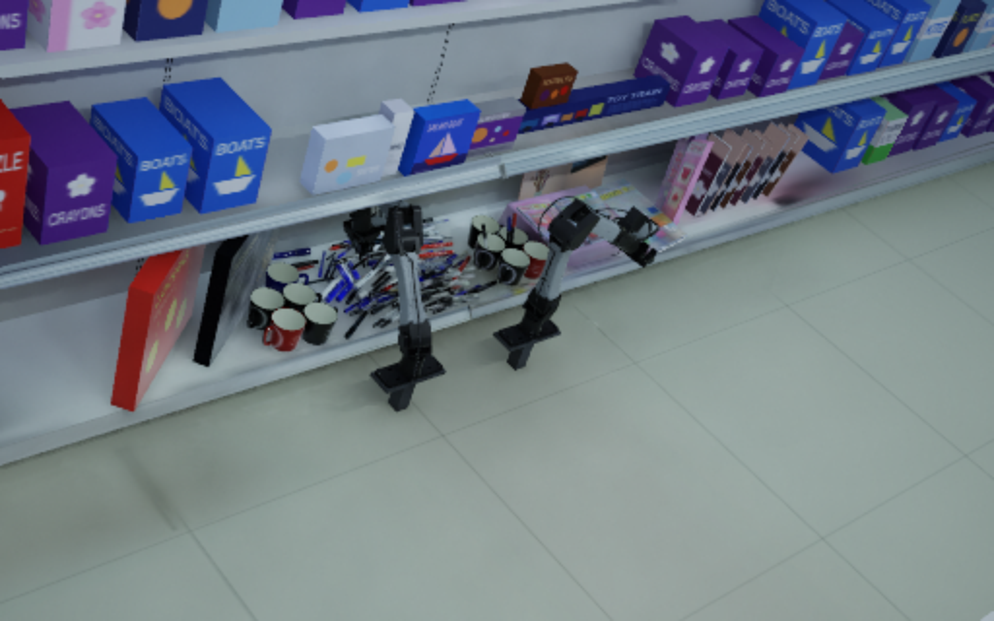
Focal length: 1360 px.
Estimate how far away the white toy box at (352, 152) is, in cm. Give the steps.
Physical span ≈ 23.4 cm
Opposite edges: (304, 162), (389, 146)
Span in the image = √((389 − 304)² + (162 − 146)²) = 86 px
Distance from the camera = focal length × physical span / span in the image = 1360 × 23.4 / 86 = 370.0 cm
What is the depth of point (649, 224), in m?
4.08
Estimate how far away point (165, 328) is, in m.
3.40
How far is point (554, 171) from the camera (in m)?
4.55
